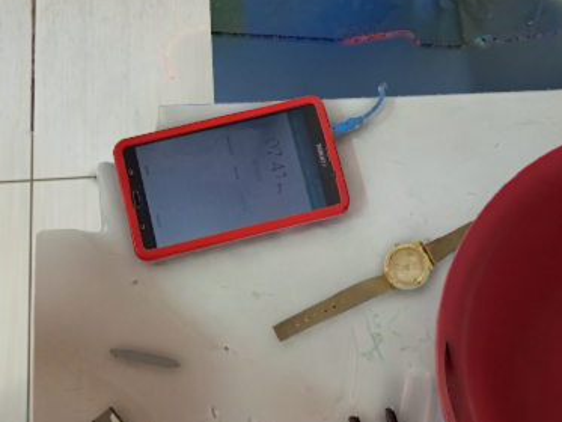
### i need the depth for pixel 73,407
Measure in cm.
89.0 cm

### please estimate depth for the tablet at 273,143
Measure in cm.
94.1 cm

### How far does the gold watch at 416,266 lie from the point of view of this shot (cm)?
91.3 cm

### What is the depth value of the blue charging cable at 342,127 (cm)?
94.6 cm

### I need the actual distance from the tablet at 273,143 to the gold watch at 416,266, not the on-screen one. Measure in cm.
16.0 cm

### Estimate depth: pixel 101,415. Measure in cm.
88.6 cm

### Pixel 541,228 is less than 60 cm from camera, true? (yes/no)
no

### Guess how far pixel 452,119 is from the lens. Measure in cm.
96.1 cm

